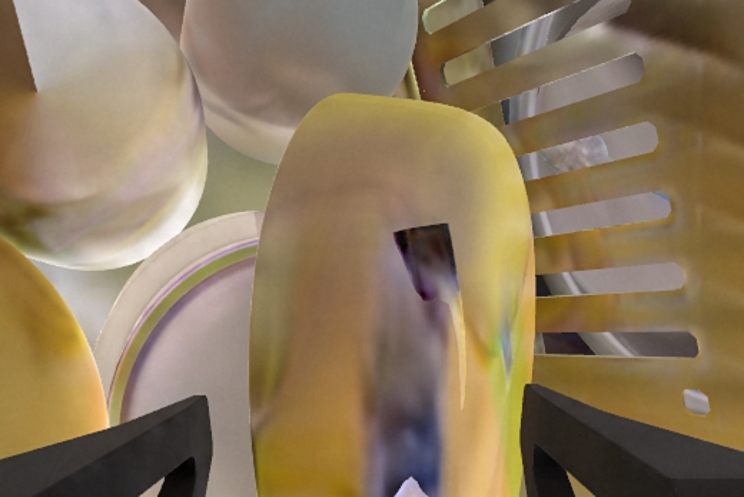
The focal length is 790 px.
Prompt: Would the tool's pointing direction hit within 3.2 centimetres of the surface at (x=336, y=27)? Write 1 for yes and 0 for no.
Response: 0

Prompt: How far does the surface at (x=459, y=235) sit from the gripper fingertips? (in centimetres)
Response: I estimate 4.4 centimetres.

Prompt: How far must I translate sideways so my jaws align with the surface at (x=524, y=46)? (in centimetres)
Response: Estimate: 6.9 centimetres to the right.

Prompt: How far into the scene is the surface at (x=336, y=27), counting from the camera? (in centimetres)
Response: About 21.0 centimetres from the camera.

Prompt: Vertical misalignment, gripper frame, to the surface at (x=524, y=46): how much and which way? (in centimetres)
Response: Moving 4.7 centimetres up aligns it.

